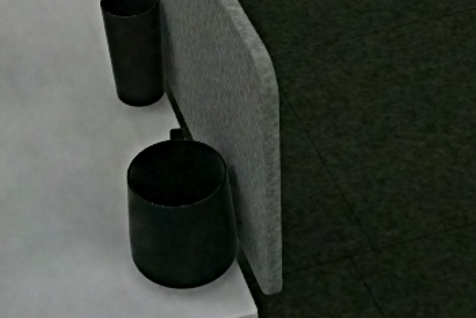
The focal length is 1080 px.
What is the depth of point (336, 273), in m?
1.93
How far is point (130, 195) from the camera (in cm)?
113.0
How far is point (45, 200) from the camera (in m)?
1.30
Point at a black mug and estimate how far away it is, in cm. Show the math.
Location: (172, 246)
Edge pixels: (171, 129), (189, 289)
Apparent size = √((189 - 171)² + (289 - 129)²) = 161 px
Real size ≈ 17.8 cm
Depth = focal length · real size / apparent size = 1080 · 17.8 / 161 = 119.4 cm
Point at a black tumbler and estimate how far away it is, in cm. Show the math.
Location: (141, 64)
Edge pixels: (108, 47), (162, 43)
Apparent size = √((162 - 108)² + (47 - 43)²) = 54 px
Real size ≈ 6.9 cm
Depth = focal length · real size / apparent size = 1080 · 6.9 / 54 = 138.0 cm
